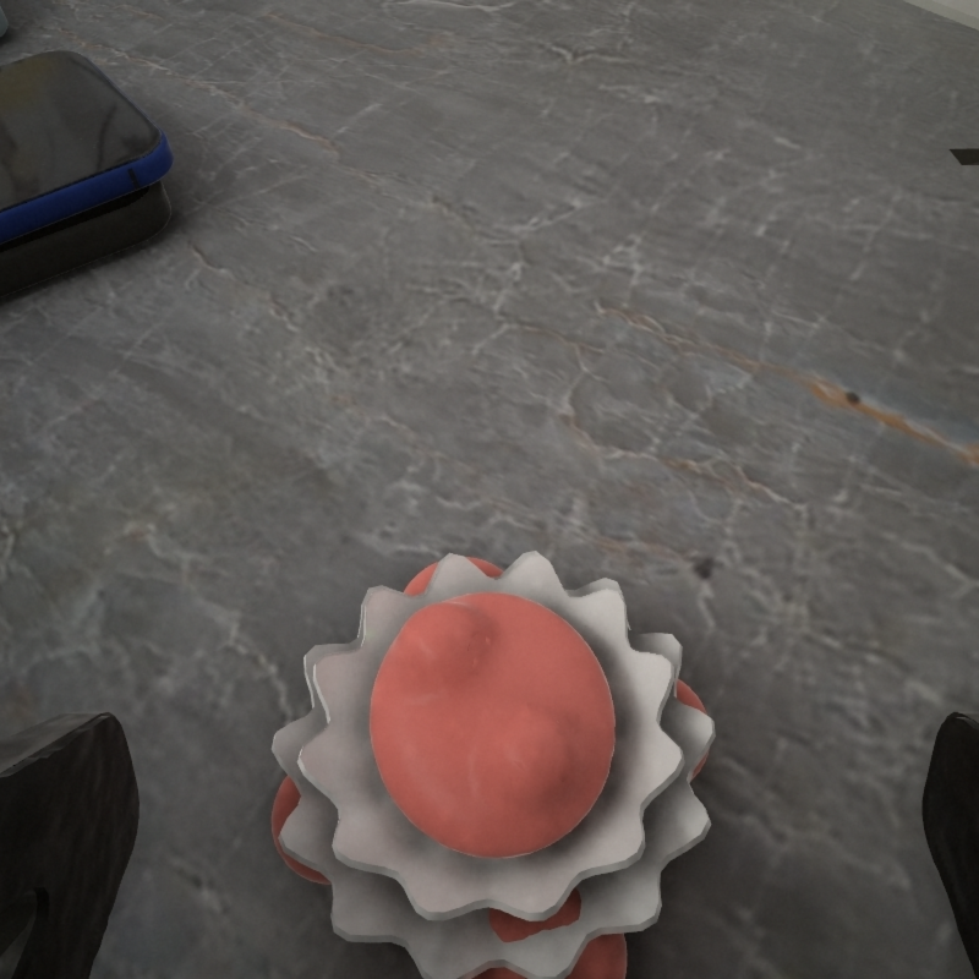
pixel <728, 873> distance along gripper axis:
1.1 cm
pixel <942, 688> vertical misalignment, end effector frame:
down by 1.7 cm
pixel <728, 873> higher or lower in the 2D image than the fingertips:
lower
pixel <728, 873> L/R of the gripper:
right
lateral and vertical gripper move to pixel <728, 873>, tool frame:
right by 2.9 cm, down by 3.1 cm
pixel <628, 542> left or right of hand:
right
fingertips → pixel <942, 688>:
7.9 cm
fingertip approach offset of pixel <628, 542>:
6.1 cm
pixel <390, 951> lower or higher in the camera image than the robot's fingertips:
lower
